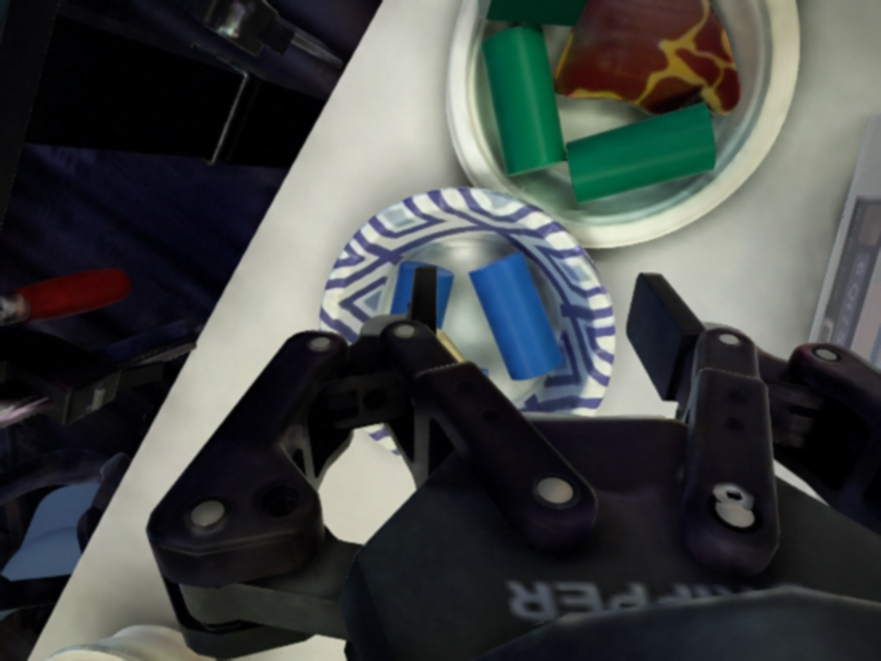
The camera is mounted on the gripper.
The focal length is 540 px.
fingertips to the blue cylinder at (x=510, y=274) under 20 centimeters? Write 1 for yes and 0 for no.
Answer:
1
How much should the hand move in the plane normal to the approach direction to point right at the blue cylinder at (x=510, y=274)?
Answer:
Right: 0.4 centimeters, then down: 3.2 centimeters
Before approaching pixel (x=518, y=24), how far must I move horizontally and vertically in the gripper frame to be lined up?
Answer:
Right: 0.8 centimeters, then up: 7.3 centimeters
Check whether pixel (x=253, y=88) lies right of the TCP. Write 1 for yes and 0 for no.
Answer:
0
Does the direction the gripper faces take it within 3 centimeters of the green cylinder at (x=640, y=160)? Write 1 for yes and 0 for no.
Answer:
0
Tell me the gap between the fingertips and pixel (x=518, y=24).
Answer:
15.9 centimeters
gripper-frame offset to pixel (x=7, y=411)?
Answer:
Left: 21.7 centimeters, then down: 7.2 centimeters, then forward: 3.0 centimeters
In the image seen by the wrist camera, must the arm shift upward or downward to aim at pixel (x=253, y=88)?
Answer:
Up
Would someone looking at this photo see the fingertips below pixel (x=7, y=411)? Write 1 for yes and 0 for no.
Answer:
0
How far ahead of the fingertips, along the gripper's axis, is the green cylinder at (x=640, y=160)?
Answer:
8.7 centimeters
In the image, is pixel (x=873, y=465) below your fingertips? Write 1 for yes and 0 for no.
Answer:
1
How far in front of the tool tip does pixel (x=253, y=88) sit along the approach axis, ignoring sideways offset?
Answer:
31.2 centimeters
